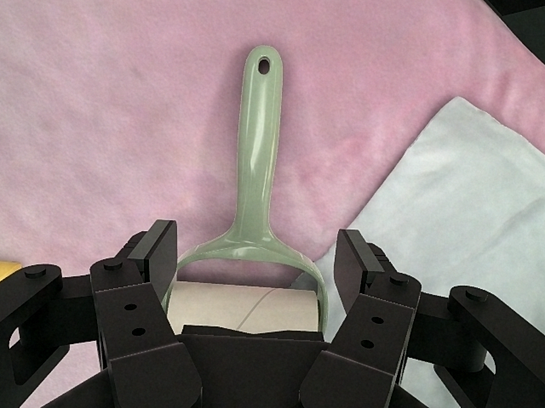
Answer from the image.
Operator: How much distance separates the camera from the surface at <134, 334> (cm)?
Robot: 7.5 centimetres
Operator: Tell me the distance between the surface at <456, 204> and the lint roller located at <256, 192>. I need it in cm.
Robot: 14.1 centimetres
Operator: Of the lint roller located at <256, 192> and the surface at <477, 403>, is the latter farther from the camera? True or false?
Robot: False
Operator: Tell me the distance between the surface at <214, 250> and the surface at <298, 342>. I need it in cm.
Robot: 17.0 centimetres
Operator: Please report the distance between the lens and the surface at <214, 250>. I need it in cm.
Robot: 24.9 centimetres
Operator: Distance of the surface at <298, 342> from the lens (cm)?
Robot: 8.4 centimetres
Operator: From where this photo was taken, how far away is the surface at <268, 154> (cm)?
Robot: 23.4 centimetres
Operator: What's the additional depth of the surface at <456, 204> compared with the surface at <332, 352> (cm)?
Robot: 20.6 centimetres
